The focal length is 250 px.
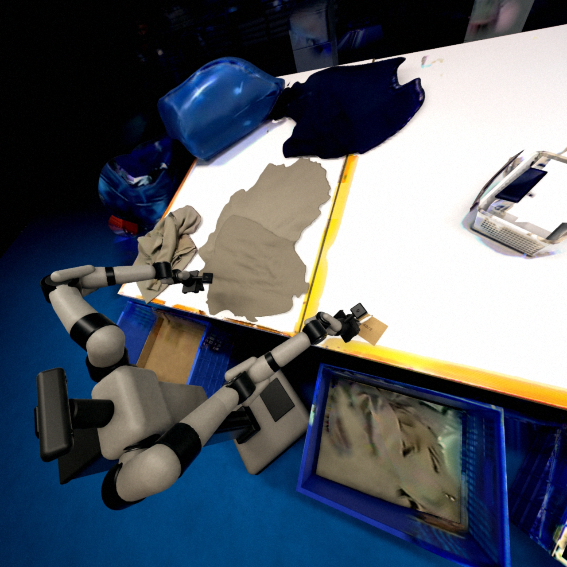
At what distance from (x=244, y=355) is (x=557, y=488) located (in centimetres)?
169.2

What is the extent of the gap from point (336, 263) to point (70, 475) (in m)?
1.063

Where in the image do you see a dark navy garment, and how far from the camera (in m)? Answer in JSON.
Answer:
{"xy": [322, 106], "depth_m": 1.445}

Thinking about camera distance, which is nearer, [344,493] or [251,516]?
[344,493]

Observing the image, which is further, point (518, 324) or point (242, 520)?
point (242, 520)

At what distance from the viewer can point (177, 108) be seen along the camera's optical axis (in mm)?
1593

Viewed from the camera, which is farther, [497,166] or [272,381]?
[272,381]

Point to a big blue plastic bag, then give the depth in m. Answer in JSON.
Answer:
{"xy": [214, 97], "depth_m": 1.546}

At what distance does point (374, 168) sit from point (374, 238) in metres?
0.442

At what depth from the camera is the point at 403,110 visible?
1335mm

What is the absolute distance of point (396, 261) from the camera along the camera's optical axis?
40.62 inches

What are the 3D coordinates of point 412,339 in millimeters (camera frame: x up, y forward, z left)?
(-202, 888, -466)

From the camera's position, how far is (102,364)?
2.099 feet

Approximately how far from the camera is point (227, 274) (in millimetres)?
1204

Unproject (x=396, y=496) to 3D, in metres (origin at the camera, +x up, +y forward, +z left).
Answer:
(-1.031, 1.187, -0.545)

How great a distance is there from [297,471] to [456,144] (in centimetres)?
198.6

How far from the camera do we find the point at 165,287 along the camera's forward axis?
4.394 feet

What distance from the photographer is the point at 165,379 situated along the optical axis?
78.17 inches

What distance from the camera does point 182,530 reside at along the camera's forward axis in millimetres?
1523
